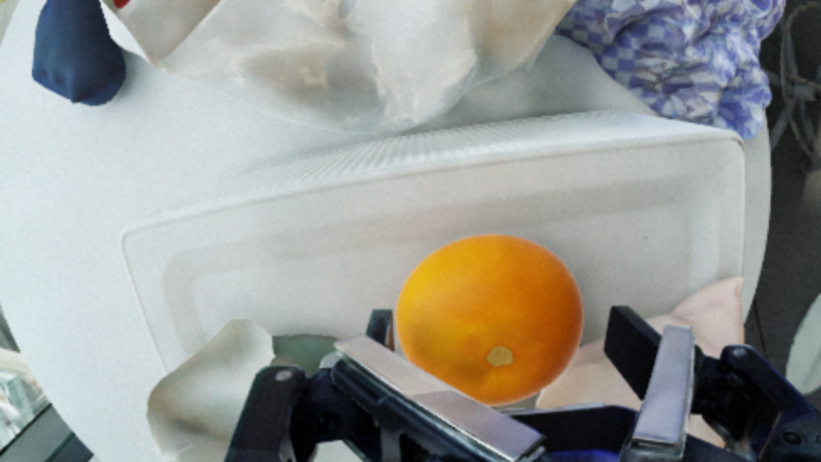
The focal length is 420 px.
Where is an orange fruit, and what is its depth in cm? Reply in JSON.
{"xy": [516, 309], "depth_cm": 14.8}
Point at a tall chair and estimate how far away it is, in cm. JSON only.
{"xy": [806, 88], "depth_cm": 85.2}
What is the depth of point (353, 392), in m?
0.10
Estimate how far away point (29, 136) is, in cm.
30.3
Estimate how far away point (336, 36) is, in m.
0.19
